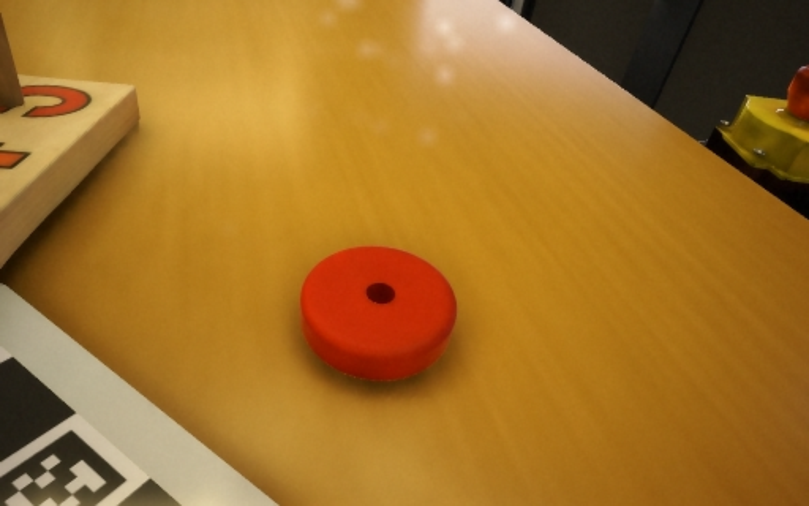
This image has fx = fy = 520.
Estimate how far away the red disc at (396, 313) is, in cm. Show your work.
True size: about 3.6 cm
Edge pixels: (300, 313), (456, 313)
Size in pixels = 456 - 300 = 156 px
Distance = focal length * true size / size in pixels = 520 * 3.6 / 156 = 12.0 cm
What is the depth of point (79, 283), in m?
0.13
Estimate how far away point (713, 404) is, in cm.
12.4
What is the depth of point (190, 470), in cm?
8.9
